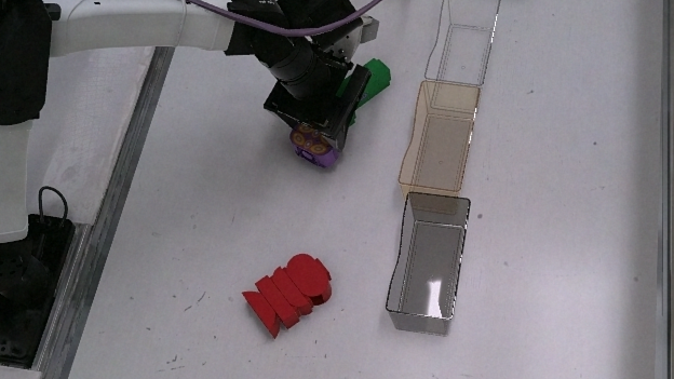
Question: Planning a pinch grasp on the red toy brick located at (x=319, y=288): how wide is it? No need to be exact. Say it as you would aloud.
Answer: four centimetres

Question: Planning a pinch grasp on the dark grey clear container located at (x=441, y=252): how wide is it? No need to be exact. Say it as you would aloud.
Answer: eight centimetres

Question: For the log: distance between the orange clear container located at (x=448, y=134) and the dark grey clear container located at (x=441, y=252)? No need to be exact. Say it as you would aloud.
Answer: eighteen centimetres

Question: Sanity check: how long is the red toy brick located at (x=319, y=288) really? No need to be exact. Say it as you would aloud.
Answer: seven centimetres

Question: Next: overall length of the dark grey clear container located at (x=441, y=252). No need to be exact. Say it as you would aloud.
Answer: seventeen centimetres

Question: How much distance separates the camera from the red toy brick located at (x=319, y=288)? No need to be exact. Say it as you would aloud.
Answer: ninety-five centimetres

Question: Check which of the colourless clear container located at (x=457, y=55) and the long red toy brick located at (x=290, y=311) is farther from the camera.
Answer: the colourless clear container

